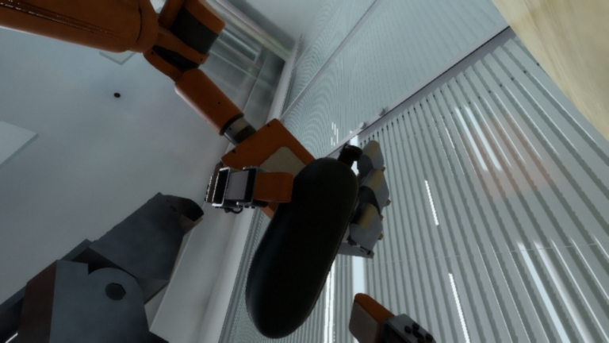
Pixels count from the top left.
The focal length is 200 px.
The black glasses case at x=327, y=198 and the spot at x=277, y=311: distance?
1. 0.05 m 2. 0.10 m
2.
Is it the black glasses case at x=327, y=198 or the spot at x=232, y=123 that's farther from the camera?
1. the black glasses case at x=327, y=198 2. the spot at x=232, y=123
2.
Which of the spot at x=277, y=311 and the spot at x=216, y=96 is at the front, depth-wise?
1. the spot at x=216, y=96 2. the spot at x=277, y=311
2.
Which is the closer of the two, the spot at x=135, y=46 or the spot at x=318, y=179?
1. the spot at x=135, y=46 2. the spot at x=318, y=179
2.
Estimate how far the spot at x=231, y=104 lies from the spot at x=216, y=96 in the physical scene. No need to be exact.
0.02 m.
Camera-to-spot at x=163, y=68 range?
1. 0.27 m 2. 0.58 m
1.
How far is the spot at x=231, y=104 from me, looking through this camera?
1. 0.29 m 2. 0.16 m
1.
How far from the spot at x=163, y=68 is the spot at x=318, y=179?
1. 0.54 m 2. 0.38 m 3. 0.27 m 4. 0.76 m
3.
